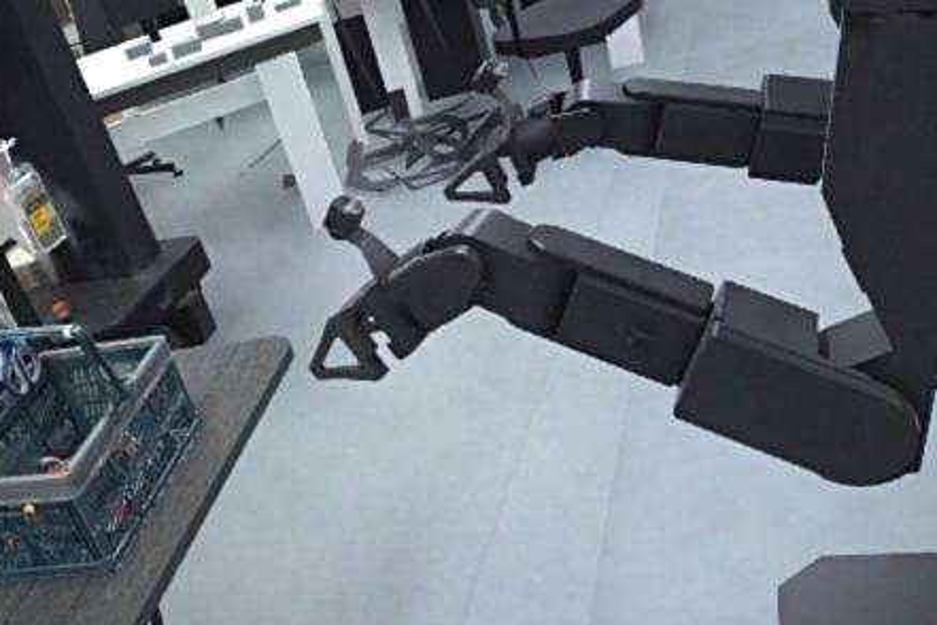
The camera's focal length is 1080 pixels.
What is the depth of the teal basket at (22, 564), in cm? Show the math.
Physical span ≈ 29.2 cm
Edges: (50, 327), (72, 576)
Apparent span = √((72 - 50)² + (576 - 327)²) = 250 px
Depth = focal length · physical span / apparent span = 1080 · 29.2 / 250 = 126.1 cm
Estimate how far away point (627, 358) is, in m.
0.844
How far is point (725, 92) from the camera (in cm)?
119.5
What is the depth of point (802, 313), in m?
0.825
